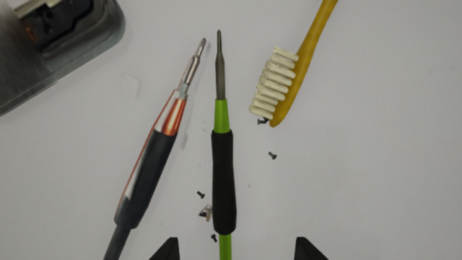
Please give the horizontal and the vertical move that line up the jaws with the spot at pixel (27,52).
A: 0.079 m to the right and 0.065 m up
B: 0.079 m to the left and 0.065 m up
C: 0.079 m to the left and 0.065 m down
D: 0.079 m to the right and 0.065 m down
B: 0.079 m to the left and 0.065 m up

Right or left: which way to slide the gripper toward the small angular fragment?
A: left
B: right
A: left

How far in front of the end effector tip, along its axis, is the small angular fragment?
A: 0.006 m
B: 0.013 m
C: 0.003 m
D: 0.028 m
D: 0.028 m

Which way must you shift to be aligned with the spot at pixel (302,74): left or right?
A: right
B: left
A: right

